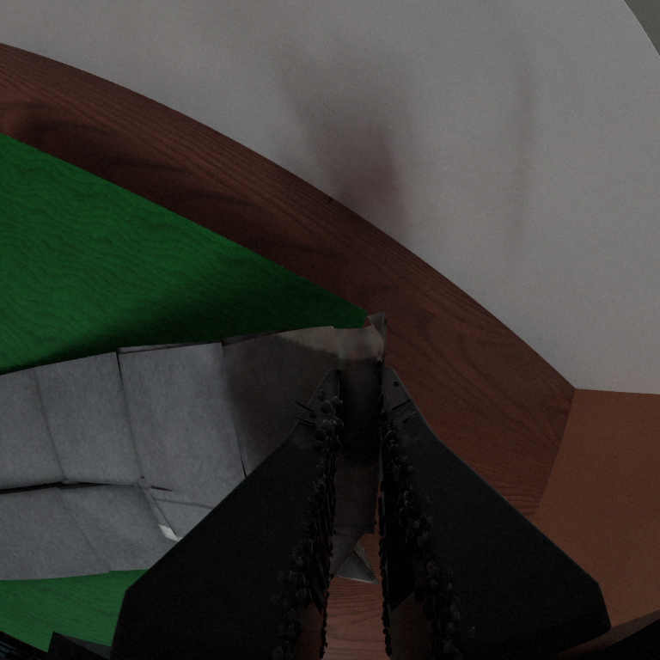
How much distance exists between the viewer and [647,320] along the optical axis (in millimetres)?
294

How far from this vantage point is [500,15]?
0.394 feet

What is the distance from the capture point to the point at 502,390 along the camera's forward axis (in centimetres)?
50.2

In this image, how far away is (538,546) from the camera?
3.1 cm

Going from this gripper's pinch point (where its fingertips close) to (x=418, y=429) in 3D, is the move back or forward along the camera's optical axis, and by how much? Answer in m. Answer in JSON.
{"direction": "back", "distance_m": 0.036}

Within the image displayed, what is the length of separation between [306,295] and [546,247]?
24.9 cm

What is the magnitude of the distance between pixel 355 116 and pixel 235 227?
0.169 m

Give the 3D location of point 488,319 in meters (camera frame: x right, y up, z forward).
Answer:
(0.245, 0.017, 0.492)

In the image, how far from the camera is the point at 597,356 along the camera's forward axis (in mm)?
440

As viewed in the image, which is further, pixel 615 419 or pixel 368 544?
pixel 615 419

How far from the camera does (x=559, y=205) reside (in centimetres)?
23.9

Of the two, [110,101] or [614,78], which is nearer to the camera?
[614,78]

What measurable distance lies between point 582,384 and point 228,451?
0.722m

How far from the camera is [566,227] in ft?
0.840

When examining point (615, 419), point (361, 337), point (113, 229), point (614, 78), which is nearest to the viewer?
point (361, 337)

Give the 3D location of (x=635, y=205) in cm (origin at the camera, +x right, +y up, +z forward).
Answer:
(24.6, 10.0, 18.6)

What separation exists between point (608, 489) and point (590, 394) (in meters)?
0.209

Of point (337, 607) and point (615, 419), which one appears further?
point (615, 419)

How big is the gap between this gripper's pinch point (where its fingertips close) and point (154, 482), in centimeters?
14.4

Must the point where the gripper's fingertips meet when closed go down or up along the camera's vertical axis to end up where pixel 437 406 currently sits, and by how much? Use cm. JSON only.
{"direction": "down", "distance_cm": 8.8}

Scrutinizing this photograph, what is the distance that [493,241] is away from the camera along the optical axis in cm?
33.5

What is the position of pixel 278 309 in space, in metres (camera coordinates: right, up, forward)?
(-0.038, 0.015, 0.251)

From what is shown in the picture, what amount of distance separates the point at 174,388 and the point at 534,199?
0.307 metres

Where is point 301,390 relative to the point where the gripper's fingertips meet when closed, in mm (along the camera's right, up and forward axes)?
(-18, -5, 22)

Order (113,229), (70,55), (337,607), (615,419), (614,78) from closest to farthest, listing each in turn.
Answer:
(614,78), (113,229), (70,55), (337,607), (615,419)

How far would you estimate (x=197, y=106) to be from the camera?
11.90 inches

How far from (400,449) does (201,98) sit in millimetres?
381
